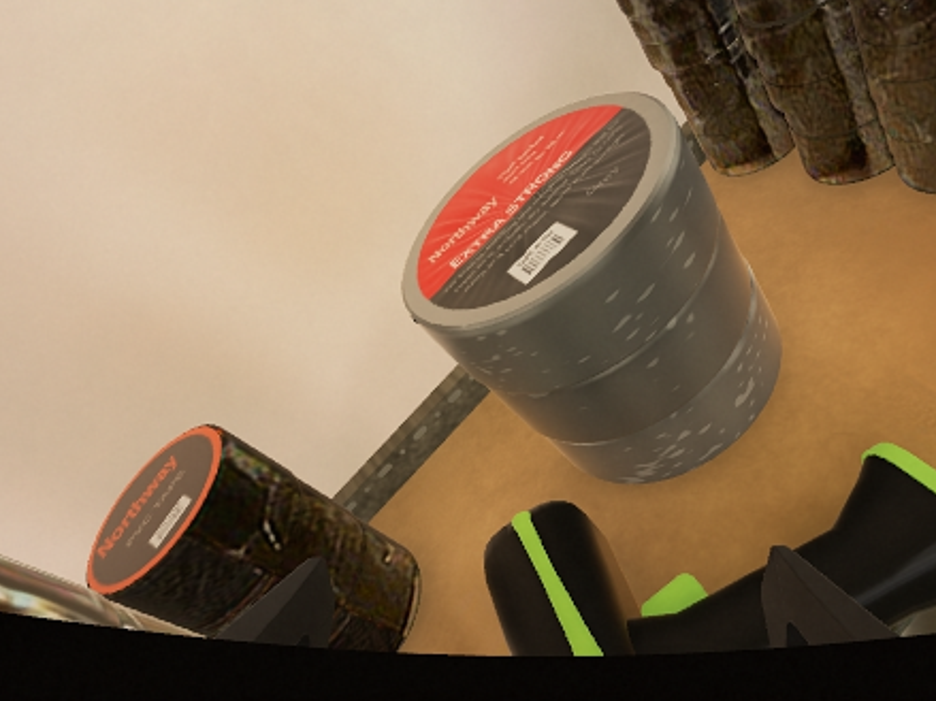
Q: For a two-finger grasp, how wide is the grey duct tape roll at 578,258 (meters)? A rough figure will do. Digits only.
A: 0.13
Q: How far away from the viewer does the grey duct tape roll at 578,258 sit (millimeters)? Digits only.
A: 266
